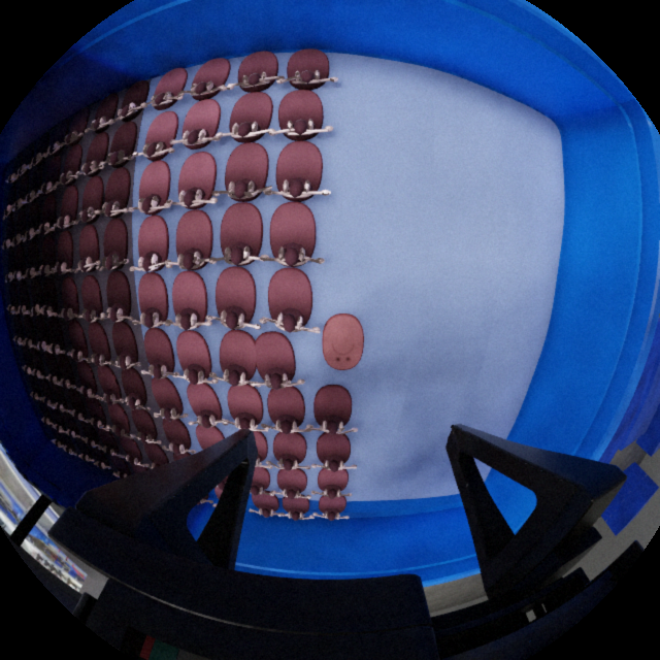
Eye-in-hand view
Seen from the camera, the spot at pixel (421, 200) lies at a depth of 13cm.
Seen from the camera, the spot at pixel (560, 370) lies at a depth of 14cm.
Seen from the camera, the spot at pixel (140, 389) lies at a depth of 16cm.
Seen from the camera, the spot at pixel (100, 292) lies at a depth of 14cm.
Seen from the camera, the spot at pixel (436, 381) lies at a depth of 16cm.
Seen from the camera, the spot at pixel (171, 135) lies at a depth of 11cm.
